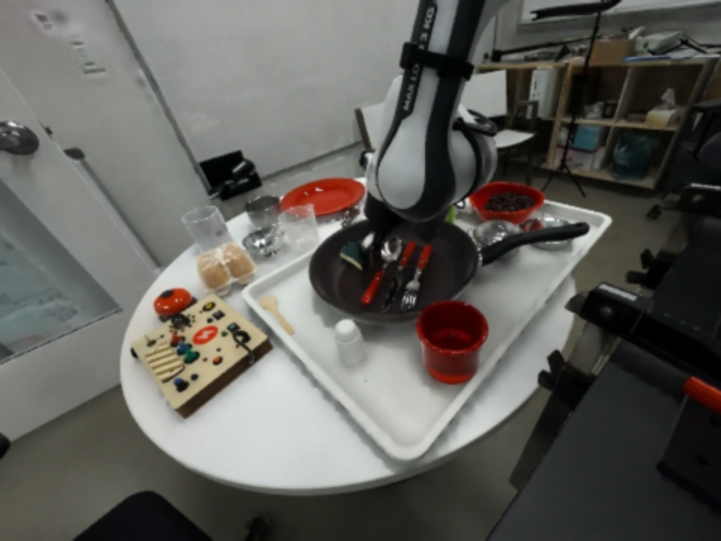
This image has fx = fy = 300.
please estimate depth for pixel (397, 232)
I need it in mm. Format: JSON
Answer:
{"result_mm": 692}
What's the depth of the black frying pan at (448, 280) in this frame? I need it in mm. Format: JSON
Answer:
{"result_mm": 560}
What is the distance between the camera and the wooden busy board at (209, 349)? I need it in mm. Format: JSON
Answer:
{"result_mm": 511}
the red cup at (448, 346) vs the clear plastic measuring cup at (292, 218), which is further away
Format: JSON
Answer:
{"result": "clear plastic measuring cup"}
